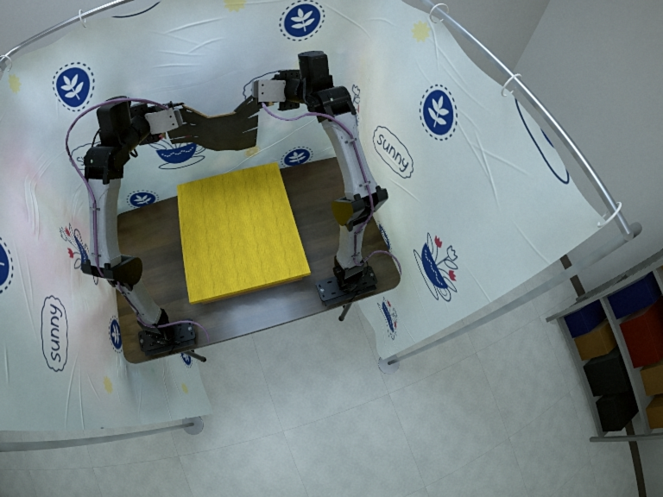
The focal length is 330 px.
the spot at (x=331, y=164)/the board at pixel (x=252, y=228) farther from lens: The spot at (x=331, y=164)
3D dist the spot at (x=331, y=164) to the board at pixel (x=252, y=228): 18.7 inches
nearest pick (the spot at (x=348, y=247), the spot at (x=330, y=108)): The spot at (x=330, y=108)
